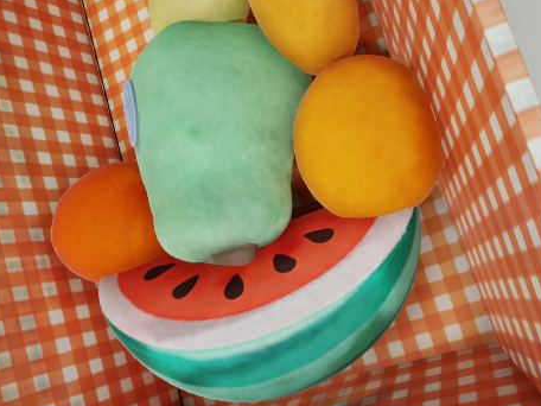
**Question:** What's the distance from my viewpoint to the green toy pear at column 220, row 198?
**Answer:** 155 mm, roughly.

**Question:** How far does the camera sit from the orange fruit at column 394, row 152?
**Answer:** Roughly 146 mm from the viewpoint.

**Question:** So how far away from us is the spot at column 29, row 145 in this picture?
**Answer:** I'd estimate 210 mm.

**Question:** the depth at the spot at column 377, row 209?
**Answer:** That's 154 mm.

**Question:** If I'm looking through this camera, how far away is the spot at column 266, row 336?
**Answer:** Looks like 143 mm.

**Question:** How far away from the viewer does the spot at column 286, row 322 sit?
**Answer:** Approximately 143 mm.

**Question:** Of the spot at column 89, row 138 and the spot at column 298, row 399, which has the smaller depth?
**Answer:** It looks like the spot at column 298, row 399 is nearer.

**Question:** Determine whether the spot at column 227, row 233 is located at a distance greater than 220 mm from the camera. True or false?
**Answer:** False.

